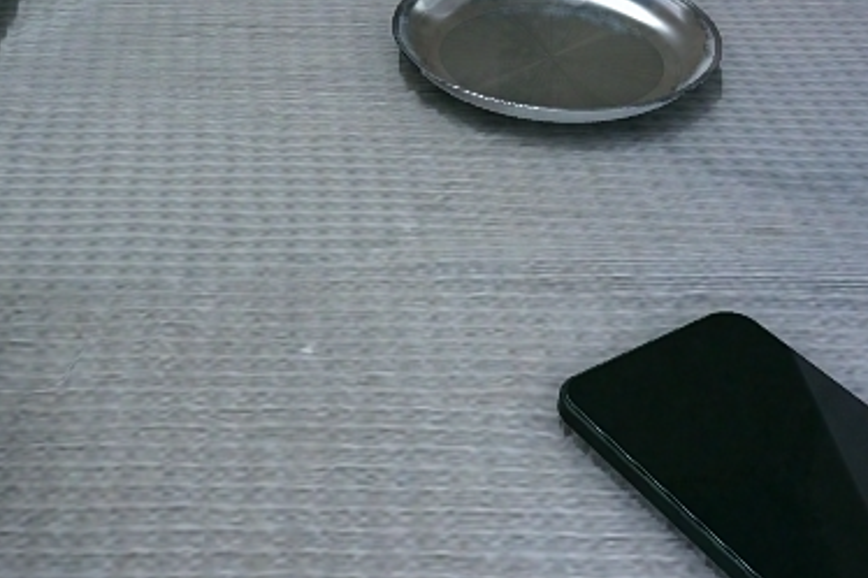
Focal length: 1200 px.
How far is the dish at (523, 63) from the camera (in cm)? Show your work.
True span ≈ 13.5 cm
Edges: (397, 41), (721, 41)
Span in pixels = 721 - 397 = 324 px
Distance from the camera = focal length × true span / span in pixels = 1200 × 13.5 / 324 = 50.0 cm
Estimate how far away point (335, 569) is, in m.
0.316
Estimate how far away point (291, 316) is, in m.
0.393
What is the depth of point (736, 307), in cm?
39.4
